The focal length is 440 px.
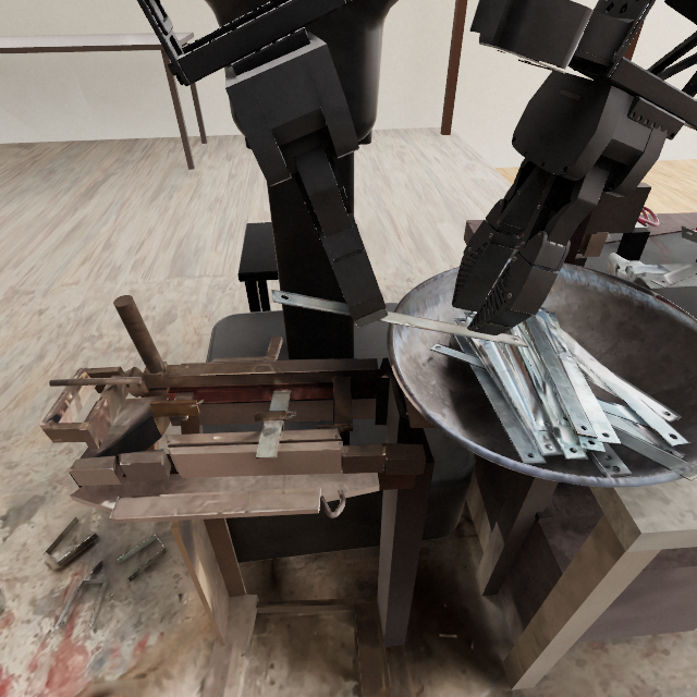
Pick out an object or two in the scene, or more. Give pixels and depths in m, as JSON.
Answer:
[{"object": "silver metal strip", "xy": [566, 387], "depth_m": 0.431}, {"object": "loose strip", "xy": [569, 438], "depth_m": 0.386}]

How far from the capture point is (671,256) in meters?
0.77

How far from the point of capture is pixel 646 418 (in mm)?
409

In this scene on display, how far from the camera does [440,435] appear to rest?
0.92m

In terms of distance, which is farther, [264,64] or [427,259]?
[427,259]

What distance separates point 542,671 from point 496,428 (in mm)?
609

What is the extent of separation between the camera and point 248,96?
0.722 ft

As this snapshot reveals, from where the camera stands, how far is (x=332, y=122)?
0.752 feet

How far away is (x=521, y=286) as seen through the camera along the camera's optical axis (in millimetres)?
322

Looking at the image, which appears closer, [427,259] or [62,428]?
[62,428]

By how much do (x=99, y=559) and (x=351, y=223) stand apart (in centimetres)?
113.5

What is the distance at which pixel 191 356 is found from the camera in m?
1.62

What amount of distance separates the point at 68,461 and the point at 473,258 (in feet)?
4.37

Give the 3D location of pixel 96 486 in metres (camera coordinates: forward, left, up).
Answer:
(0.474, 0.269, -0.147)

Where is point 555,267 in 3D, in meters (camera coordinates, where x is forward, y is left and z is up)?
(0.320, -0.149, 0.058)

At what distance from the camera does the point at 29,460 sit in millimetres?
1275

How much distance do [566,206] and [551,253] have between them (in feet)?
0.11

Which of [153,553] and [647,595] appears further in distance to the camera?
[153,553]
